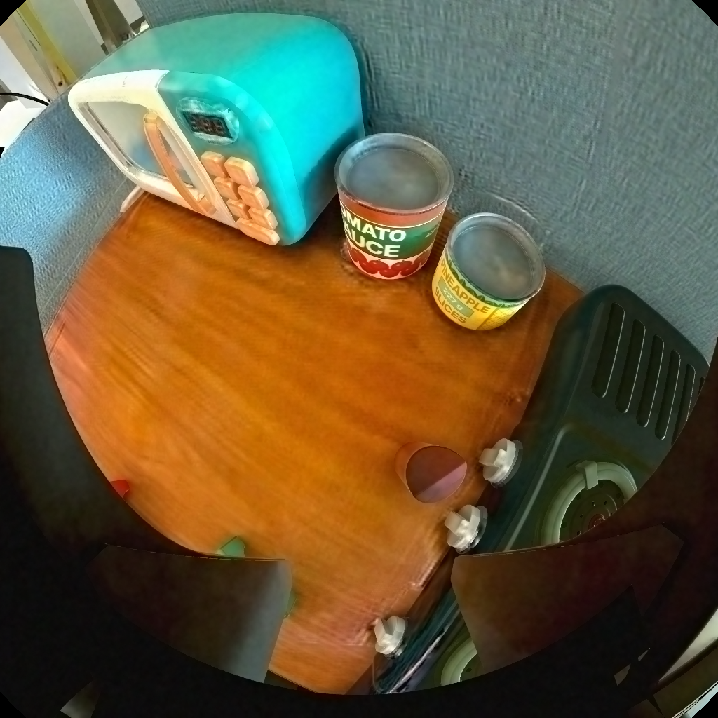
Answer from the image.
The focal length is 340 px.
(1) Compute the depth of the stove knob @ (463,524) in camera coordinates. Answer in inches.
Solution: ~6.9 inches
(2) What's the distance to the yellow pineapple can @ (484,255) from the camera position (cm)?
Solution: ~19.4 centimetres
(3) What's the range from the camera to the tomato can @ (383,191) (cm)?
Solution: ~17.7 centimetres
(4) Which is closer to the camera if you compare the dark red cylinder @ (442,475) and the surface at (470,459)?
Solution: The dark red cylinder @ (442,475)
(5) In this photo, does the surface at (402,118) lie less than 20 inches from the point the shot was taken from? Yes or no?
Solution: Yes
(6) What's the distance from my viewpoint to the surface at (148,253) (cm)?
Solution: ~25.5 centimetres
